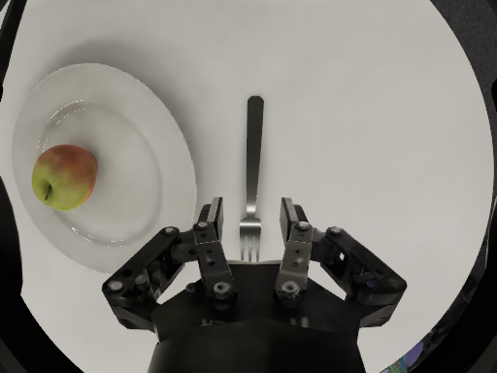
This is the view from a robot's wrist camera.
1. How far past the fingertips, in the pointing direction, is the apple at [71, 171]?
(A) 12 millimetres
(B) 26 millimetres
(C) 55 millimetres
(A) 12 millimetres
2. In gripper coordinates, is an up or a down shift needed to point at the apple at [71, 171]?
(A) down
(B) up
(B) up
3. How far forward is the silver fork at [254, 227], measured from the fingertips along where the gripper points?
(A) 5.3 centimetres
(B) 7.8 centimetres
(B) 7.8 centimetres
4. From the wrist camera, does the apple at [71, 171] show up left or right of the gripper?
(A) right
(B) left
(B) left
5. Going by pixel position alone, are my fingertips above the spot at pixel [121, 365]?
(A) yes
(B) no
(A) yes
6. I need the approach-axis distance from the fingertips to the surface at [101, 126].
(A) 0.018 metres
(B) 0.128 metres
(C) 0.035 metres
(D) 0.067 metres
(D) 0.067 metres
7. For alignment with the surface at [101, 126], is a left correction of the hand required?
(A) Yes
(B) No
(A) Yes
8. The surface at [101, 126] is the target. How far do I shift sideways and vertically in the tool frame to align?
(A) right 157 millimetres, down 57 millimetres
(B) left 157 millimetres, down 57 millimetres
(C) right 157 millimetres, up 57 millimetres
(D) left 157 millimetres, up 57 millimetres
(D) left 157 millimetres, up 57 millimetres
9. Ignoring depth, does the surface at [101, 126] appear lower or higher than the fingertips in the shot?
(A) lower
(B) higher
(B) higher
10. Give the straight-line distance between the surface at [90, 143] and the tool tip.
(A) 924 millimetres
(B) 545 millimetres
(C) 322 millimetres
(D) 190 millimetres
(D) 190 millimetres
